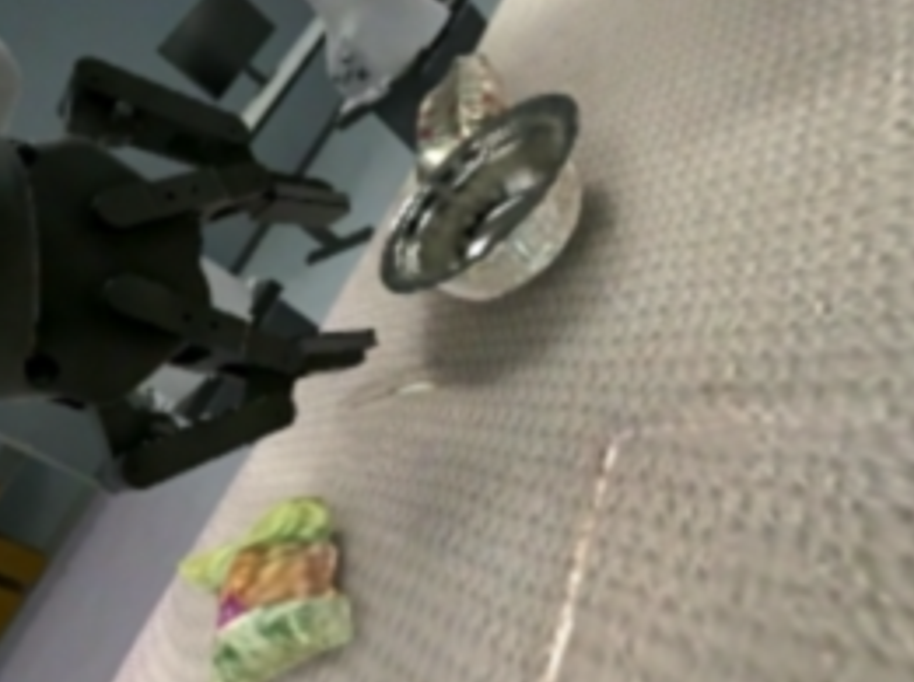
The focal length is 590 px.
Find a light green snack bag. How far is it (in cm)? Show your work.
Location: (260, 606)
Endpoints: (250, 528), (283, 670)
Apparent size = sqrt((283 - 250)^2 + (670 - 528)^2) = 146 px
Physical size ≈ 6.4 cm
Depth = focal length * physical size / apparent size = 590 * 6.4 / 146 = 25.9 cm
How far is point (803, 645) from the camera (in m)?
0.135
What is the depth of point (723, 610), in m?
0.151
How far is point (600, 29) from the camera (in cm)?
42.1
